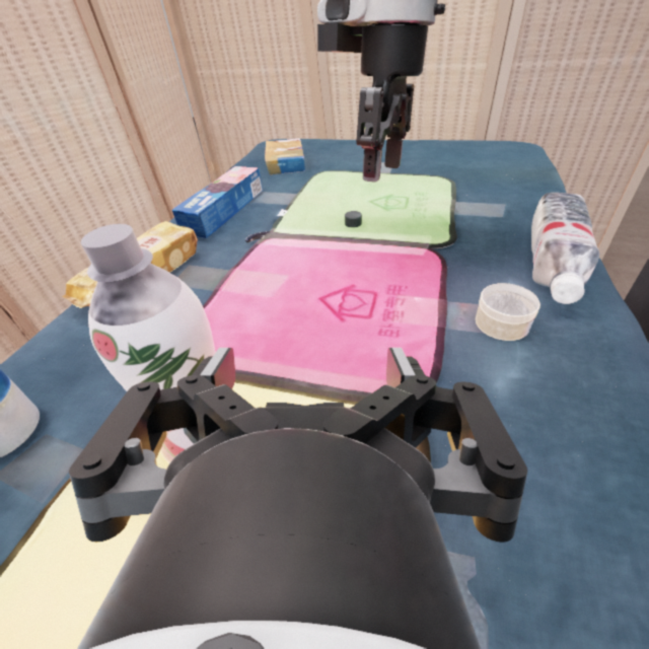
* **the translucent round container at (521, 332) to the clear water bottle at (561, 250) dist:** 11.9cm
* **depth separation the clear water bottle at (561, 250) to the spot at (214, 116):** 95.4cm
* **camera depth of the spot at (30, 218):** 86.1cm
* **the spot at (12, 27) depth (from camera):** 73.3cm
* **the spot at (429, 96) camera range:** 114.3cm
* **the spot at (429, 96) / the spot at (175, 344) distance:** 123.2cm
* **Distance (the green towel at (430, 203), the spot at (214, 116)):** 108.7cm
